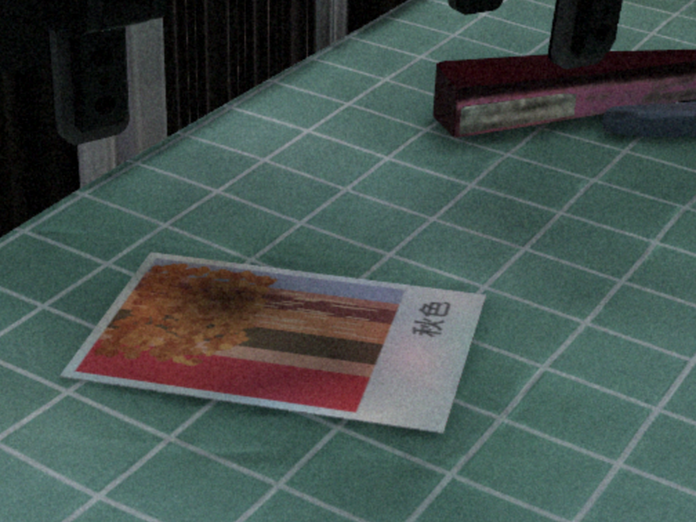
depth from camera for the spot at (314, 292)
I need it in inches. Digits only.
23.6
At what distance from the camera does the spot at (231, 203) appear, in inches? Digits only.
26.2
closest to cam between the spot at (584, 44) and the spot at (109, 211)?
spot at (584, 44)
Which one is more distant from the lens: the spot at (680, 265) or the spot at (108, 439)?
spot at (680, 265)
